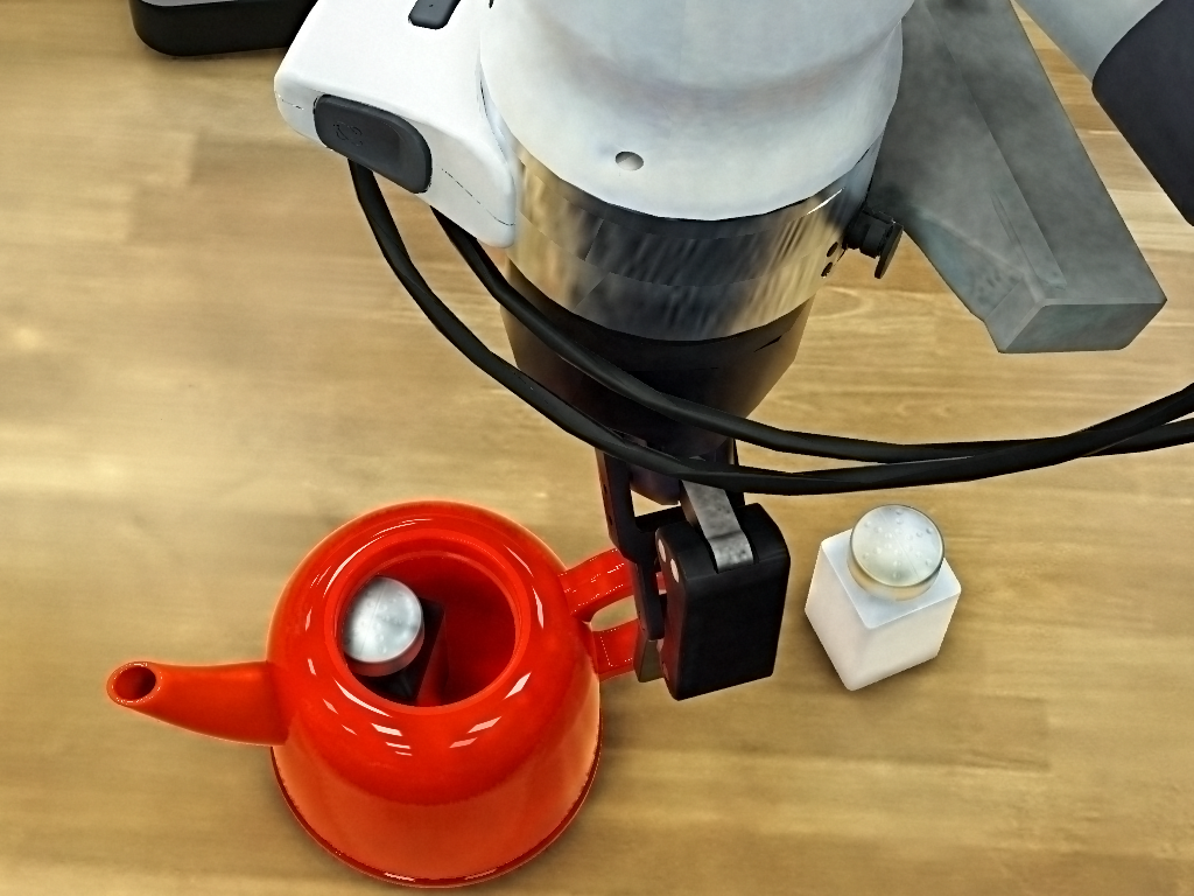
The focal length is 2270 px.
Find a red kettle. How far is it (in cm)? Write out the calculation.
Position in the image: (531, 659)
Edge pixels: (293, 815), (503, 515)
Size in pixels = √((503 - 293)² + (815 - 515)²) = 366 px
Physical size ≈ 11.9 cm
Distance = focal length · physical size / size in pixels = 2270 · 11.9 / 366 = 73.8 cm
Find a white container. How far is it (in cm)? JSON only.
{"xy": [892, 628], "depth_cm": 72.8}
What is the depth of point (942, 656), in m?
0.772
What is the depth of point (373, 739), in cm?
66.4
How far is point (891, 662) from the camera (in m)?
0.755
